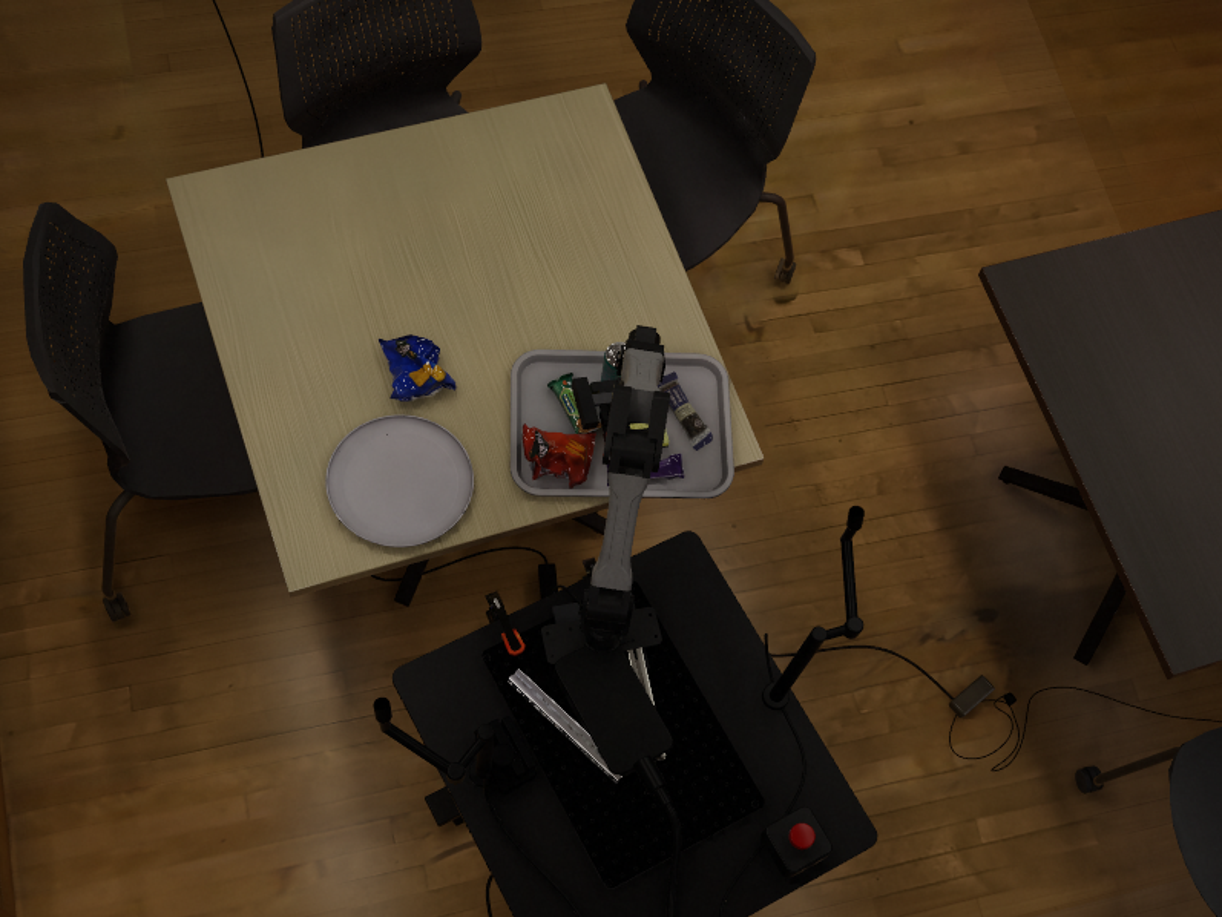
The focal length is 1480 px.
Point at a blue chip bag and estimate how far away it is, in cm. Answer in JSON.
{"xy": [402, 356], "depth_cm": 274.5}
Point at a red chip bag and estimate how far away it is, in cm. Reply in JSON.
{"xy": [542, 453], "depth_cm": 265.8}
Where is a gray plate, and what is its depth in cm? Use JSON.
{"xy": [408, 496], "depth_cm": 268.6}
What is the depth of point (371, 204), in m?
2.910
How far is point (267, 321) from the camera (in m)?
2.792
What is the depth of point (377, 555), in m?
2.645
